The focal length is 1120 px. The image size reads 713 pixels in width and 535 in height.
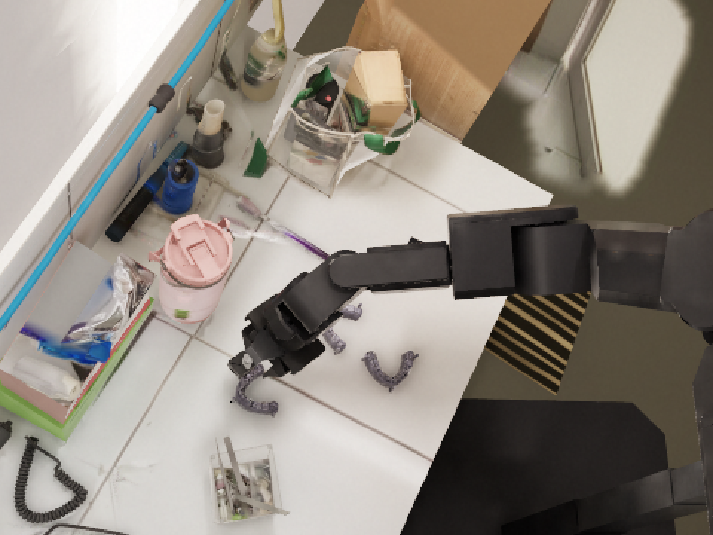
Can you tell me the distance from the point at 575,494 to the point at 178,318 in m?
0.84

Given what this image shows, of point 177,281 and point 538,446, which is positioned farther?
point 538,446

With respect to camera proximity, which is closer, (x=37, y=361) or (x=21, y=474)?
(x=37, y=361)

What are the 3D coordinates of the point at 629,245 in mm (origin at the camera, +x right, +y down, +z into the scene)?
(294, -23, 1195)

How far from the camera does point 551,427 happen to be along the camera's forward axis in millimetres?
2074

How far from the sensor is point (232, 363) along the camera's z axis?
141.7 centimetres

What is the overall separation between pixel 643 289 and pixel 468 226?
27.2 cm

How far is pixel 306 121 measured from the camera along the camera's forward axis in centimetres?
167.8

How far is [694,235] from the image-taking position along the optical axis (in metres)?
1.08

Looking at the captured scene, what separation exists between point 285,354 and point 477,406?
0.68 metres

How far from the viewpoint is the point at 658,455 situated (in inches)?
82.61

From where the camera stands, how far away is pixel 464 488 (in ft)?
6.57

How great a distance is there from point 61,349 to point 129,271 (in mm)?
133

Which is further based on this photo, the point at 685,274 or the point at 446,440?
the point at 446,440

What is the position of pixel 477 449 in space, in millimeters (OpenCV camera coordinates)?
(221, 332, 2031)

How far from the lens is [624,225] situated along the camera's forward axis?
1.29m

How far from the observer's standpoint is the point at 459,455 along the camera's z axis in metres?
2.02
